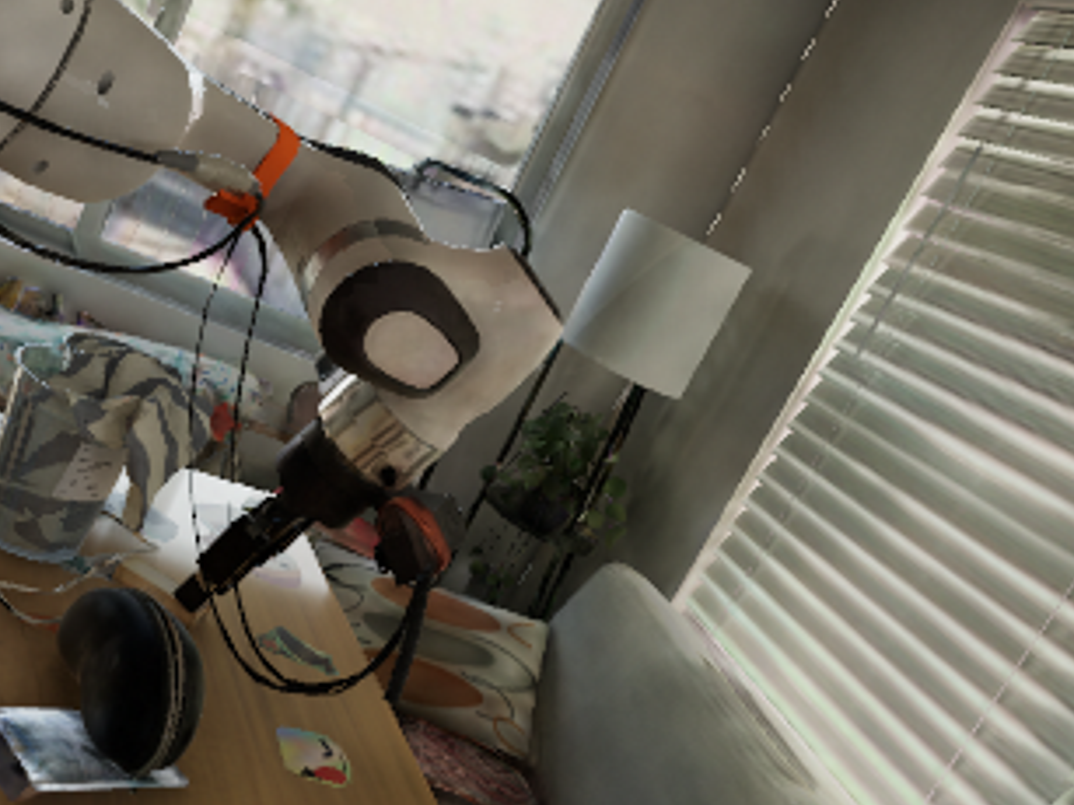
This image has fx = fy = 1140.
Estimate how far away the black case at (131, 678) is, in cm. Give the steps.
Actual span ≈ 7.1 cm
Endpoints: (80, 696), (198, 655)
Span in the image = √((198 − 80)² + (696 − 655)²) = 125 px
Distance = focal length × actual span ÷ span in the image = 1140 × 7.1 ÷ 125 = 64.8 cm
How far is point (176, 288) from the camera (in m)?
2.453
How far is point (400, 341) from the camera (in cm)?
71.3
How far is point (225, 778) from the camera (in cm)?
71.9
